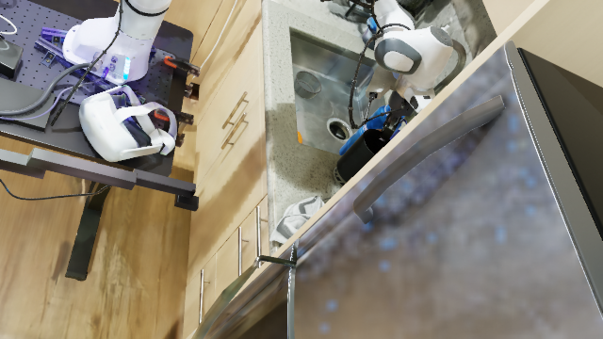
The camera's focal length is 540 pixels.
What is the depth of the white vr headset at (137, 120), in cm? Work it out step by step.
Physical size ≈ 24.3 cm
Opposite edges: (82, 128), (175, 116)
Apparent size = √((175 - 82)² + (128 - 116)²) = 94 px
Depth = focal length · physical size / apparent size = 540 · 24.3 / 94 = 139.6 cm
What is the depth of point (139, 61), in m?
1.444
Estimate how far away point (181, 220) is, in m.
2.272
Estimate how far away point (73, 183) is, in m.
2.124
